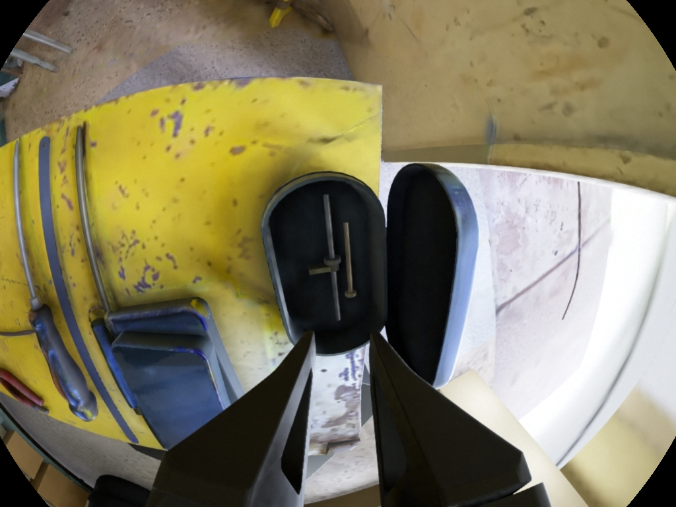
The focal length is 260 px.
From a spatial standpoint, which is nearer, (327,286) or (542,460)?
(327,286)

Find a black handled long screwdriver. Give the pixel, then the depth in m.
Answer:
(78,139), 0.096 m

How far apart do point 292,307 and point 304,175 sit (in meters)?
0.083

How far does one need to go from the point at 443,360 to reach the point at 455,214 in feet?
0.181

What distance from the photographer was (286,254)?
0.149 metres

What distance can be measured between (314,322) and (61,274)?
0.653 ft

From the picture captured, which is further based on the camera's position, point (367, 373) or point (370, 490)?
point (370, 490)

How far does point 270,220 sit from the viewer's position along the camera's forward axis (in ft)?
0.464

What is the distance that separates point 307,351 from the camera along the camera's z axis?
0.269 ft

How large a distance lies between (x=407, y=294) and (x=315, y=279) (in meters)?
0.055

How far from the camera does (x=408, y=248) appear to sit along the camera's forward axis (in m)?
0.129

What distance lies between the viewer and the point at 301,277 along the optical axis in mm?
155

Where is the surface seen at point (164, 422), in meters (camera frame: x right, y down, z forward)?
(-0.128, 0.124, 0.138)

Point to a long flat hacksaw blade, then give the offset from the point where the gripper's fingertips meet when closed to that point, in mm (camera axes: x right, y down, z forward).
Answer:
(90, 366), offset (-221, 64, 40)

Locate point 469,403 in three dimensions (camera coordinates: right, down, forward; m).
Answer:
(0.505, 0.574, 0.816)

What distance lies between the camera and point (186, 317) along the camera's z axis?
0.441 feet

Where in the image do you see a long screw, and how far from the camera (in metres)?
[350,294], 0.157 metres

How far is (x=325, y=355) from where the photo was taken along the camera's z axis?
0.147m

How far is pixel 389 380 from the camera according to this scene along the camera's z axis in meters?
0.065

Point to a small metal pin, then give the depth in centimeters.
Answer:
(316, 269), 14.7 centimeters

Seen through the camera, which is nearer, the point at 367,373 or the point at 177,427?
the point at 177,427
